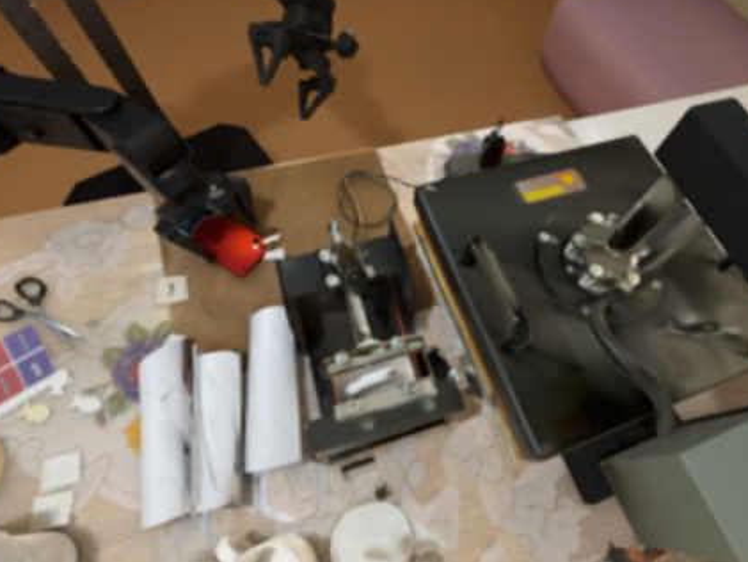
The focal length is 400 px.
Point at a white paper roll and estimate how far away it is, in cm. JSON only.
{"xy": [164, 372], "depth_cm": 54.3}
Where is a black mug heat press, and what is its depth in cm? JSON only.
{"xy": [386, 392], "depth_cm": 46.6}
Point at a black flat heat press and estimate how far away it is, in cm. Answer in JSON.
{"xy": [617, 290], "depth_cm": 49.3}
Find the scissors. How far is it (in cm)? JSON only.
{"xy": [39, 317], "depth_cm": 59.9}
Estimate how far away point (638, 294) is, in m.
0.52
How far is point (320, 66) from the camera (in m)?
0.68
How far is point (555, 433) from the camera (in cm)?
44.1
